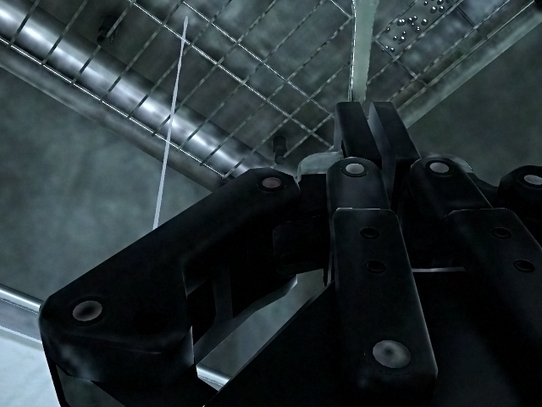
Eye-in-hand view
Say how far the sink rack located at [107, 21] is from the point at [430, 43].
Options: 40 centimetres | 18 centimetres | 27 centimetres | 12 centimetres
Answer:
27 centimetres
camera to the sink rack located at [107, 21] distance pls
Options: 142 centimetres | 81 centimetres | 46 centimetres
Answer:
46 centimetres
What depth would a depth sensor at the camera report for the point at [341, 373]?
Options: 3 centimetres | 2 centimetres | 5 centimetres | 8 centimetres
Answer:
8 centimetres
